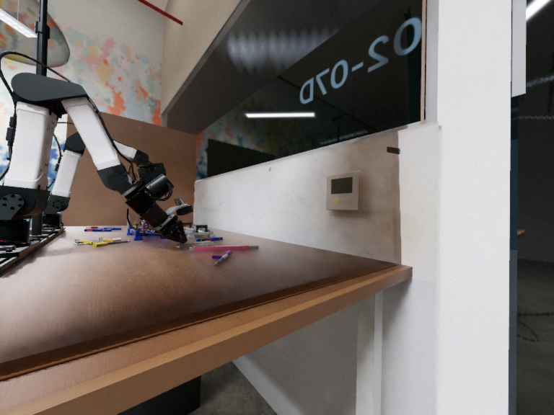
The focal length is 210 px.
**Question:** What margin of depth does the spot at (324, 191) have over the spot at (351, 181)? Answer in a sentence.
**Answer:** How much farther the spot at (324, 191) is than the spot at (351, 181) from the camera: 10 cm.

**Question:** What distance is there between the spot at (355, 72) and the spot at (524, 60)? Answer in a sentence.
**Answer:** From the spot at (355, 72) to the spot at (524, 60) it is 42 cm.

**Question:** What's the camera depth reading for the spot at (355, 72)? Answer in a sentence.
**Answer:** The camera is separated from the spot at (355, 72) by 74 cm.

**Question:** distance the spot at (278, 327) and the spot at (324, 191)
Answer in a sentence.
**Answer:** Between the spot at (278, 327) and the spot at (324, 191), the distance is 57 cm.

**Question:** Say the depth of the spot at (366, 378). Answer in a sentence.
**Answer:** In camera coordinates, the spot at (366, 378) has a depth of 53 cm.

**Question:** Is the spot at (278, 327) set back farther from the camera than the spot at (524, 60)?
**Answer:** No.

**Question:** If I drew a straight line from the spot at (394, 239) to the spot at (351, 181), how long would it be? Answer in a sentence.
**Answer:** The straight-line distance between the spot at (394, 239) and the spot at (351, 181) is 20 cm.

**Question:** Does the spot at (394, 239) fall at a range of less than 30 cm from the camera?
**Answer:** No.

